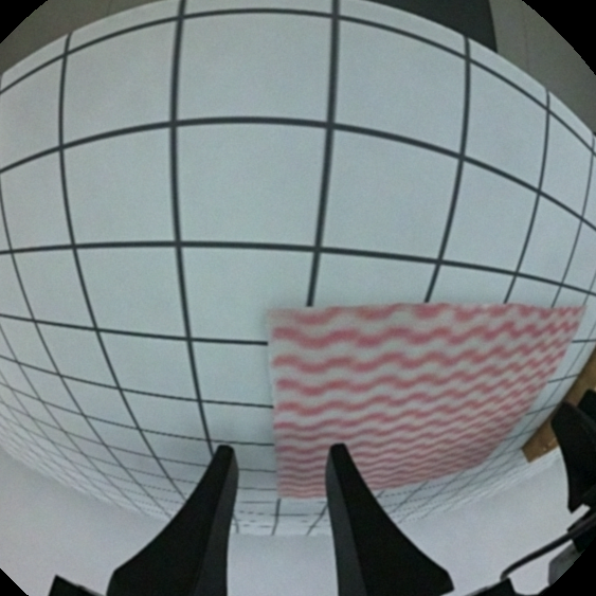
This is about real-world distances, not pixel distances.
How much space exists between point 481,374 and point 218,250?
0.144 metres

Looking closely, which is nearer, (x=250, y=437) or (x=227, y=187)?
(x=227, y=187)

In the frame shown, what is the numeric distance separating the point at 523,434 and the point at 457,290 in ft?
0.795

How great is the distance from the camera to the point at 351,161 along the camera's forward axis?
0.236 ft

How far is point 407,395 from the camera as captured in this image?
4.76 inches

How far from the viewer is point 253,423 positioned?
129 millimetres

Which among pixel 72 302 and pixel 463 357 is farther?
pixel 463 357

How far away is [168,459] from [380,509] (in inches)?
6.19

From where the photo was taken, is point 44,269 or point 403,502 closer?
point 44,269

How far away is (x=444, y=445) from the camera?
0.512 feet

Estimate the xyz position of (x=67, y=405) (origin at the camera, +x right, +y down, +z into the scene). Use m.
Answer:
(-0.159, 0.074, 0.124)

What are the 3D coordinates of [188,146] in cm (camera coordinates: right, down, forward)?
(-3.2, -4.6, 6.6)

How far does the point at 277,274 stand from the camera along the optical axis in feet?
0.292

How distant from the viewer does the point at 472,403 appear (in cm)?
13.2

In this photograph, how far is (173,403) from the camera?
11.9 cm

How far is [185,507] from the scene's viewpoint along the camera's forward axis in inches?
2.34

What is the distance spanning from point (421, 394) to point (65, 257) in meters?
0.178
